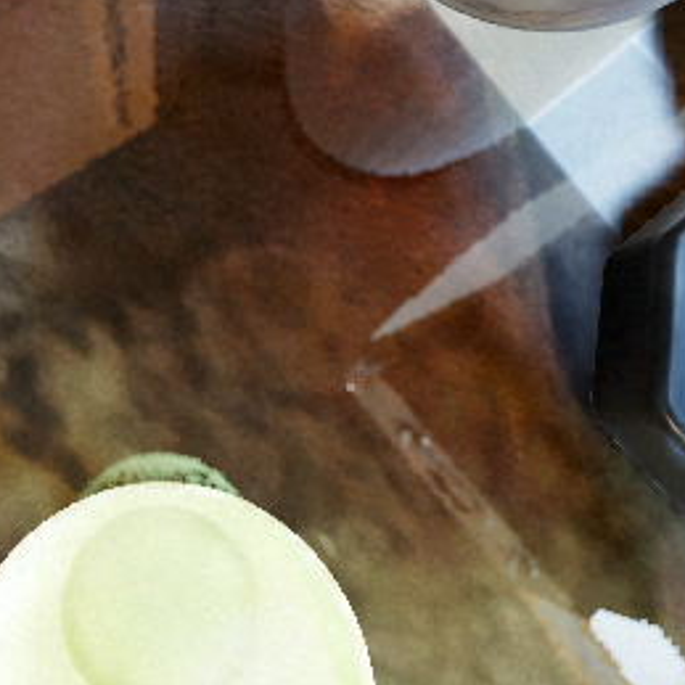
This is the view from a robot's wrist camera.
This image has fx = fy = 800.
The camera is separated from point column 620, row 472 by twenty-seven centimetres.
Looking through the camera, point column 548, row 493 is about twenty-six centimetres away.
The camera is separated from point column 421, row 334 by twenty-six centimetres.
